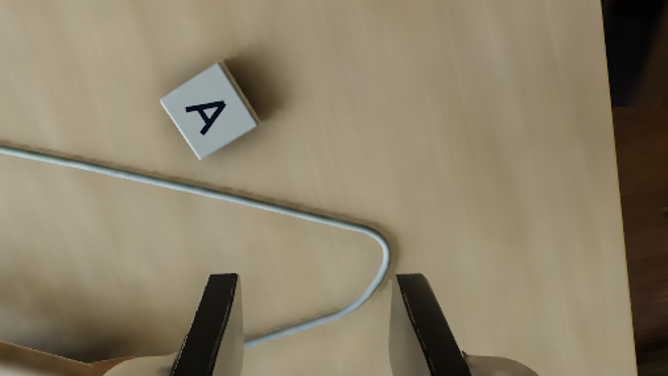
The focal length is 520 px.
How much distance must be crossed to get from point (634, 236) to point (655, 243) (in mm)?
43

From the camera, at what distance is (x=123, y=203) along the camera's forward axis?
147 mm

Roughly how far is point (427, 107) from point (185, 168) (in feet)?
0.226

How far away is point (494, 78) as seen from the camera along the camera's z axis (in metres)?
0.142

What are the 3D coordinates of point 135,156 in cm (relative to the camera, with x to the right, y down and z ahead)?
(-5.6, -0.9, 14.3)

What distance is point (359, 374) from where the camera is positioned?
0.167m

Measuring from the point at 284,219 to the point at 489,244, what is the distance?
0.061 meters

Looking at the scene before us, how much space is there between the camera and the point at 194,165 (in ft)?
0.475

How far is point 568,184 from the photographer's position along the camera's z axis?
15.1cm

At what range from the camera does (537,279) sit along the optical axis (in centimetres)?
16.0

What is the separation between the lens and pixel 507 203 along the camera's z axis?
15.2cm

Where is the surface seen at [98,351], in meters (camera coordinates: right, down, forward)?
(-0.075, 0.052, 0.160)

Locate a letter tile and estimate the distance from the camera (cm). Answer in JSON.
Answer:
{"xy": [203, 107], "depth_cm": 13.4}

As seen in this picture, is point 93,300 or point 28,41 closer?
point 28,41

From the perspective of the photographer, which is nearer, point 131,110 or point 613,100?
point 131,110

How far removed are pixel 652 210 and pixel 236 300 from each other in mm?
1040

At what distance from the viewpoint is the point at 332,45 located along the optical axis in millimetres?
137

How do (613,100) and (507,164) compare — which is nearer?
(507,164)
